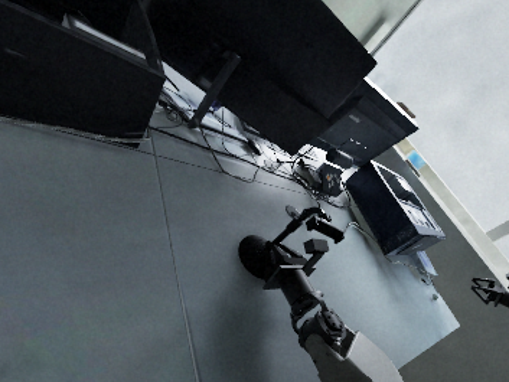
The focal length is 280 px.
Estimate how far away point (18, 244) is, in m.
0.37
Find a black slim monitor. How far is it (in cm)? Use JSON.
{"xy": [195, 7], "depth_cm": 66.7}
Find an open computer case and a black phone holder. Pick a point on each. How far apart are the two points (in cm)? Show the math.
Open computer case: pixel (407, 216), depth ≈ 109.1 cm
Black phone holder: pixel (338, 235), depth ≈ 50.5 cm
Offset across the image ≈ 37.6 cm
Depth offset = 109.1 − 50.5 = 58.6 cm
Total distance = √(offset across the image² + depth offset²) = √(37.6² + 58.6²) = 69.6 cm
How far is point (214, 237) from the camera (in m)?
0.59
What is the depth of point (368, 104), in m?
0.88
